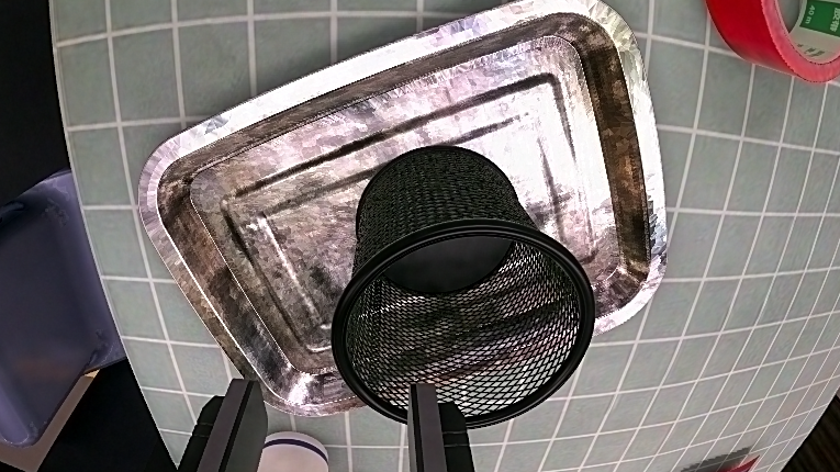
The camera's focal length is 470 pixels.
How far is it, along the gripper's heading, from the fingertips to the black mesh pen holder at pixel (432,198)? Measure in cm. It's 6.7 cm.
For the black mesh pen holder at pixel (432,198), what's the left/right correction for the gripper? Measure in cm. Just about 3.1 cm right.
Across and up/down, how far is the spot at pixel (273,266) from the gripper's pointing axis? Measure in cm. Move 4.6 cm left and 2.7 cm down.
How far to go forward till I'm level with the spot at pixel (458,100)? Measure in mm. 128 mm in the pointing direction.
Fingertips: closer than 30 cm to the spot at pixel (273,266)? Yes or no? yes
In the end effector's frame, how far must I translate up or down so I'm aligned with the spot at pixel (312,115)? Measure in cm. Go 5.5 cm up.
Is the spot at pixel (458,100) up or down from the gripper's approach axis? The gripper should go up.
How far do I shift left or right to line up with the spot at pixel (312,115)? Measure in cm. From here, 2.0 cm left.
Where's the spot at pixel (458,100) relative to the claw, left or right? Right, I think.
